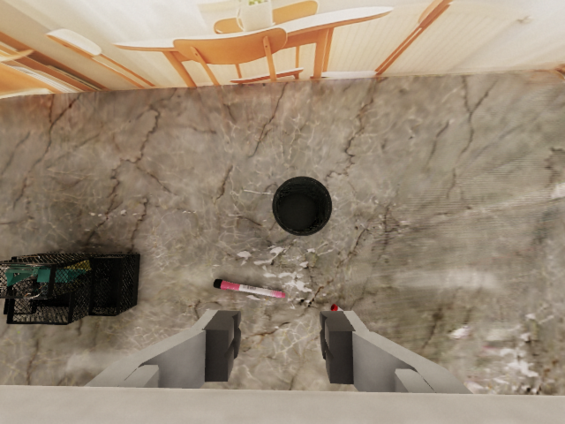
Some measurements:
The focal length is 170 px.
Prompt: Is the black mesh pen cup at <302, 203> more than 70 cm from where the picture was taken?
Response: No

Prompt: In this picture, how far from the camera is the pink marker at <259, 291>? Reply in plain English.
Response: It's roughly 32.5 cm from the lens.

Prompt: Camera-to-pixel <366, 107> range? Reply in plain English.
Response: Somewhere near 36.4 cm.

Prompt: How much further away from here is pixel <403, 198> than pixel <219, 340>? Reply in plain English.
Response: About 28.6 cm.

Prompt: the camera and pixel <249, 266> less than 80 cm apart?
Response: Yes

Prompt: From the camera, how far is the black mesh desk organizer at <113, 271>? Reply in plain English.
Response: About 34.0 cm.

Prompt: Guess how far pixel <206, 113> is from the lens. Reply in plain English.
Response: Looks like 36.8 cm.

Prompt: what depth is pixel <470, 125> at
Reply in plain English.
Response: Somewhere near 35.7 cm.

